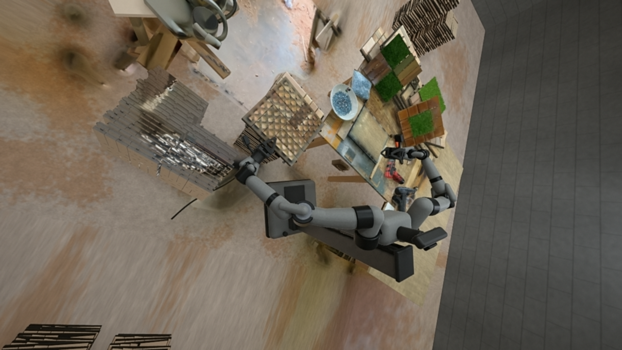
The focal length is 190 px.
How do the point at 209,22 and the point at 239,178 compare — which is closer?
the point at 239,178

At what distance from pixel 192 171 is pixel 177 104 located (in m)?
0.39

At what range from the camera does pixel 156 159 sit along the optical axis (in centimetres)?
102.7

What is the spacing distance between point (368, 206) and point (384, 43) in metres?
1.18

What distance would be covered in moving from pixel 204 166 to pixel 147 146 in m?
0.28

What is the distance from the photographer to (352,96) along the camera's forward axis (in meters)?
1.22

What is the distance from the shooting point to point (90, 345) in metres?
1.06

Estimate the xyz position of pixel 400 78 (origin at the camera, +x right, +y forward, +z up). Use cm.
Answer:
(62.6, 131.4, 68.1)

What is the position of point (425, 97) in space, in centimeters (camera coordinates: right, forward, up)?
(91.9, 150.3, 61.9)

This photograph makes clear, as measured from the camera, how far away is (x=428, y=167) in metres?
1.06

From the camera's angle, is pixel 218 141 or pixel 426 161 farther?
pixel 218 141

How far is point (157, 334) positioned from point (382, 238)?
5.597 feet

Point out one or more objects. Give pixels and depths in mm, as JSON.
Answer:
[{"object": "checkered deck tile", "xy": [386, 86], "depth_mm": 1341}]

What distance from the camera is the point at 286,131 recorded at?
0.92 m

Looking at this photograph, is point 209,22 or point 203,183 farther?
point 203,183

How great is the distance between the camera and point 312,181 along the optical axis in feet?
5.81

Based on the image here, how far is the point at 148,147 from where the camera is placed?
1011mm

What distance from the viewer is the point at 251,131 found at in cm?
113.5
